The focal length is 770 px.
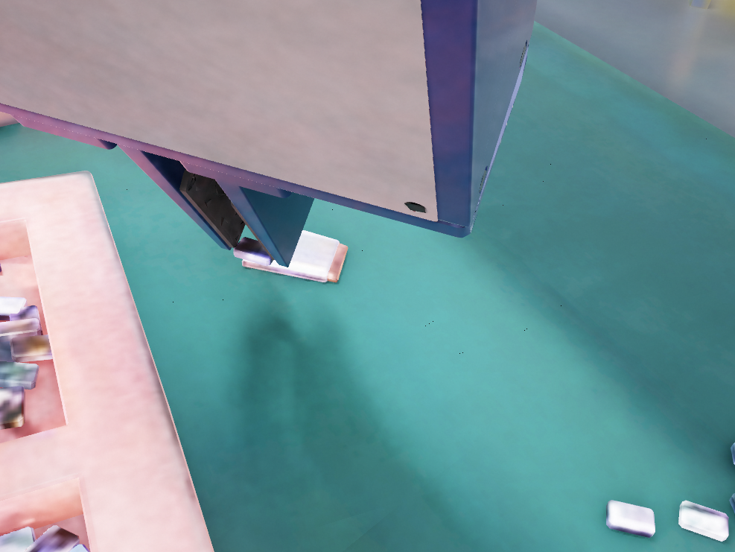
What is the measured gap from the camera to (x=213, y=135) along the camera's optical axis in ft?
0.453

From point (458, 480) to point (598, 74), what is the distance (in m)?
0.314

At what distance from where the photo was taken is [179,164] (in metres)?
0.210

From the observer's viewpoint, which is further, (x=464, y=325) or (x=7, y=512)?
(x=464, y=325)

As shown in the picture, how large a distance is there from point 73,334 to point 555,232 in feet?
0.680

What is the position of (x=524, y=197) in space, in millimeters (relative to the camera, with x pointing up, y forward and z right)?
(36, 357, 73)

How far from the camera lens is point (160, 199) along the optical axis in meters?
0.333

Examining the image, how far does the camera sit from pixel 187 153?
0.152 meters

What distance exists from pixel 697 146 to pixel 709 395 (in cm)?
18.3

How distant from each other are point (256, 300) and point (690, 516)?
0.537ft

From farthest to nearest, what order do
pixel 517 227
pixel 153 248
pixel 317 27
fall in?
pixel 517 227 > pixel 153 248 > pixel 317 27

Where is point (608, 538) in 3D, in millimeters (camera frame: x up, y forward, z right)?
(-77, 225, 71)

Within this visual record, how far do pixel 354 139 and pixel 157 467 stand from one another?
0.372ft

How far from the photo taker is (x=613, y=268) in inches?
12.69

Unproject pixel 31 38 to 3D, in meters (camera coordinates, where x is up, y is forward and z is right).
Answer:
(0.038, 0.123, -0.054)

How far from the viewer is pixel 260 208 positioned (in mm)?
210

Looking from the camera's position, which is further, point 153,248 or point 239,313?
point 153,248

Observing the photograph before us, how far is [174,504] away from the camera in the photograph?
0.609 feet

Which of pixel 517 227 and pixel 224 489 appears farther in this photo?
pixel 517 227

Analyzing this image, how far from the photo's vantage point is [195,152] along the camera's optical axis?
0.150m

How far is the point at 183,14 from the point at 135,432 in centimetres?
13.1

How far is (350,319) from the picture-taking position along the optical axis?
0.940 feet

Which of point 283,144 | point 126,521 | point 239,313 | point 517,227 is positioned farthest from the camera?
point 517,227
